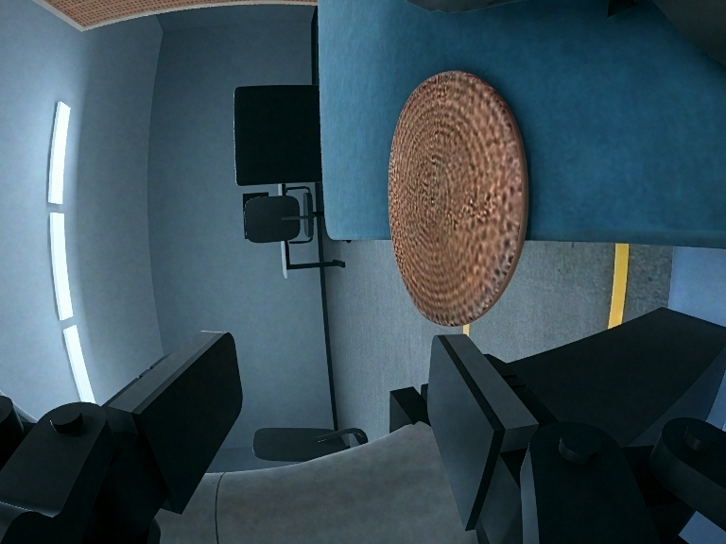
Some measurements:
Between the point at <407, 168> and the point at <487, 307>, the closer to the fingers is the point at <487, 307>.
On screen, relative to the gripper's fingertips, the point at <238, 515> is lower.
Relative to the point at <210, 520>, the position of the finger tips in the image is higher.
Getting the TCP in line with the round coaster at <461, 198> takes 58 mm to the right and 44 mm up.
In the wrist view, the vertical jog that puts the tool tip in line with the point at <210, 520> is 120 mm down.
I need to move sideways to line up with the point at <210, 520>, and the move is 76 mm to the left.
